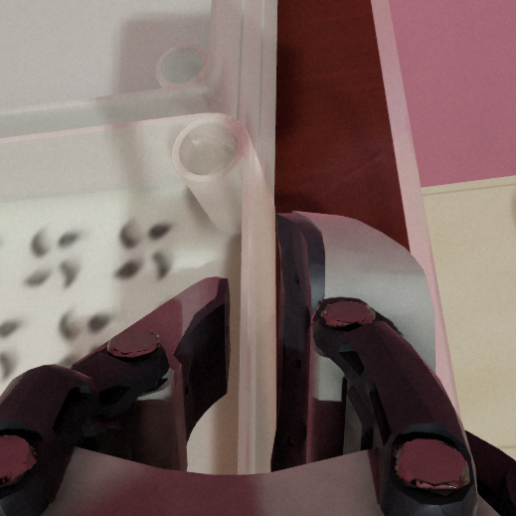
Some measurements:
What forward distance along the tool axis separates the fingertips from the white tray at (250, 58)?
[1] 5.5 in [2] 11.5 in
[1]

